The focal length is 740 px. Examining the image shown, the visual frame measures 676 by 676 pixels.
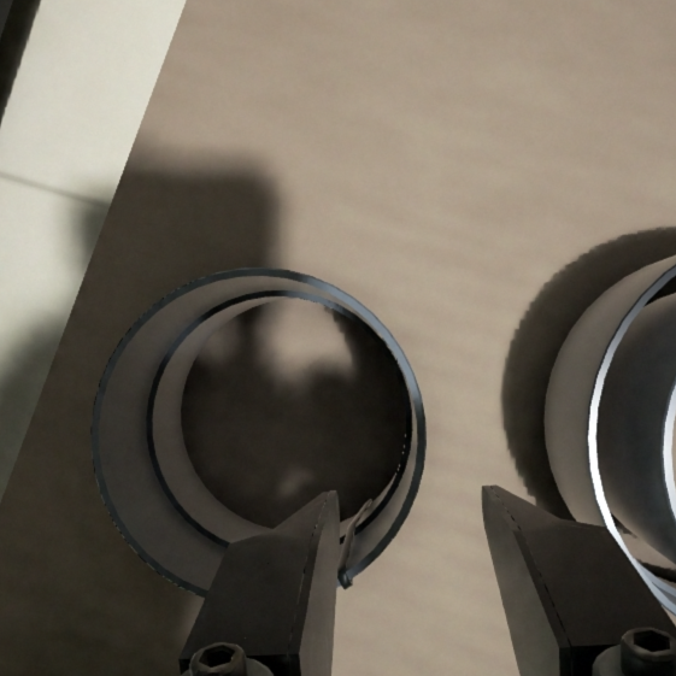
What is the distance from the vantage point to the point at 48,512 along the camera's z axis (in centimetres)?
23.2

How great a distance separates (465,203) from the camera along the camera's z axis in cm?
22.5

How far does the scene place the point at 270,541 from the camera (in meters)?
0.10

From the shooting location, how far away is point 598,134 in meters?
0.22

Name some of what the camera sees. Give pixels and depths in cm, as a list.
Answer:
- pipe socket (193, 551): 18.2 cm

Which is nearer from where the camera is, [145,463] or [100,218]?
[145,463]

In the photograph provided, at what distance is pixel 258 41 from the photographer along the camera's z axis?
23.2 cm

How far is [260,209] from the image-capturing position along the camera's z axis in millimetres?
230

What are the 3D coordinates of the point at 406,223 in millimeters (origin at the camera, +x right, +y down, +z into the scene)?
(21, -35, 226)

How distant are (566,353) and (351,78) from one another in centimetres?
10.6

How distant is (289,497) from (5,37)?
0.31 meters

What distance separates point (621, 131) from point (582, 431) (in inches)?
3.96

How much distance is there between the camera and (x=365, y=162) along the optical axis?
228mm

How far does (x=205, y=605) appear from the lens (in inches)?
3.38

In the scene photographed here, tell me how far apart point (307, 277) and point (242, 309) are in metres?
0.06

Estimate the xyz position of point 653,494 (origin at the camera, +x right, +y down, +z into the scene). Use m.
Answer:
(0.068, 0.034, 0.158)

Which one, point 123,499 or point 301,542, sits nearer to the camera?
point 301,542
